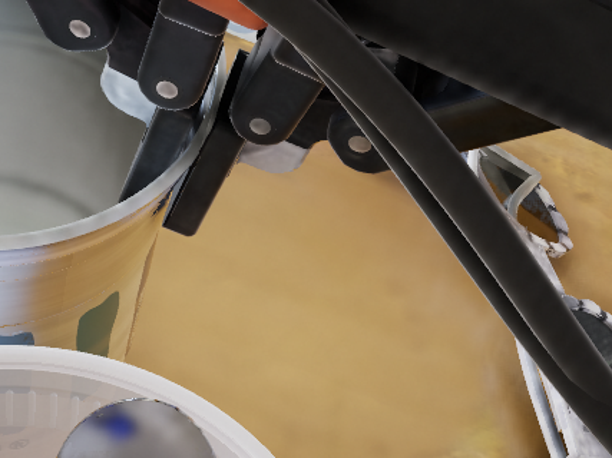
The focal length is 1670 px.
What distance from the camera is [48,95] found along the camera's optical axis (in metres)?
0.39

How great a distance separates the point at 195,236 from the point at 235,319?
31 millimetres

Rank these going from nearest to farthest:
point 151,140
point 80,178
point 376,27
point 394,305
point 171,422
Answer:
point 376,27 → point 171,422 → point 151,140 → point 80,178 → point 394,305

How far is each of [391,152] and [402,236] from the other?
1.117 ft

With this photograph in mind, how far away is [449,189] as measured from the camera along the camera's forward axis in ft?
0.52

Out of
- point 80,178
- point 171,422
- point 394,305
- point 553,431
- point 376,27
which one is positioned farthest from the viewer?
point 394,305

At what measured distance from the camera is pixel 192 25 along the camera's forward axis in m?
0.28

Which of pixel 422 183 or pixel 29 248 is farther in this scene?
pixel 29 248

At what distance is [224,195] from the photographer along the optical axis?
1.646 ft

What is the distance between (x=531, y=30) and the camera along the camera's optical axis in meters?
0.16

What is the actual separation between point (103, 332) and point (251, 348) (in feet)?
0.37

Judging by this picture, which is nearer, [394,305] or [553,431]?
[553,431]

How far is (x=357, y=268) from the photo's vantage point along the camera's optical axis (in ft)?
1.61

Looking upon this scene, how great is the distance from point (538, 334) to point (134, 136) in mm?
221

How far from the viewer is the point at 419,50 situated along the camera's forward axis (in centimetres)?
16.2

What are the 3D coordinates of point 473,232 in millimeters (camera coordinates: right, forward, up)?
(16, 161, 0)

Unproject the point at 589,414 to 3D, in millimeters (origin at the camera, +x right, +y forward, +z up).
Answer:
(31, 180, -20)

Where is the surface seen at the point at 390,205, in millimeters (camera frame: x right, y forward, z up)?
(26, 508, 7)

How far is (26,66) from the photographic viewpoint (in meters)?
0.39

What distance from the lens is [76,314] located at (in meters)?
0.34

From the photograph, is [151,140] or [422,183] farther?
[151,140]

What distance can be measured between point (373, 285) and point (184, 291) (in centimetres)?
5.6
